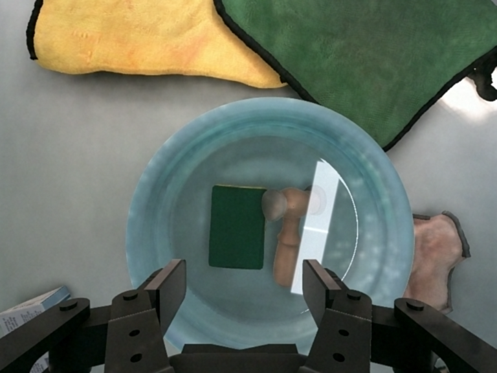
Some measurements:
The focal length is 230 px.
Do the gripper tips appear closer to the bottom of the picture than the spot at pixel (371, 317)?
no
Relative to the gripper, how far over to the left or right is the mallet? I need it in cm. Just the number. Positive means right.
+3.2
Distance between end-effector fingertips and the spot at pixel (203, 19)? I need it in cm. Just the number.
28.3
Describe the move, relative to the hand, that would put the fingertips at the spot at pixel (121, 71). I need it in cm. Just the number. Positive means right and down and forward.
-14.7, -17.9, +14.5
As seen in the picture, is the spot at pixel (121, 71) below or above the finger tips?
above
